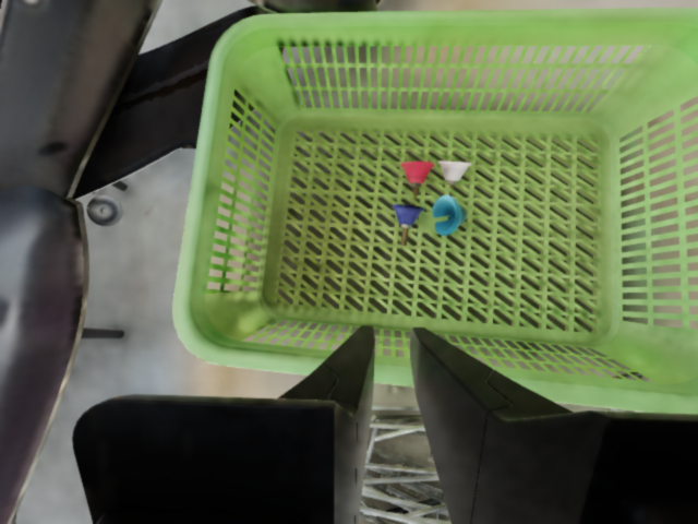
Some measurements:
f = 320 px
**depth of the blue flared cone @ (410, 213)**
21.2 cm

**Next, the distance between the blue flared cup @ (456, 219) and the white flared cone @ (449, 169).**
3.8 cm

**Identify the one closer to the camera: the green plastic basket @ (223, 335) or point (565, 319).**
The green plastic basket @ (223, 335)

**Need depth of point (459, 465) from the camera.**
6.6 cm

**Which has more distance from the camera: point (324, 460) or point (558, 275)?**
Point (558, 275)

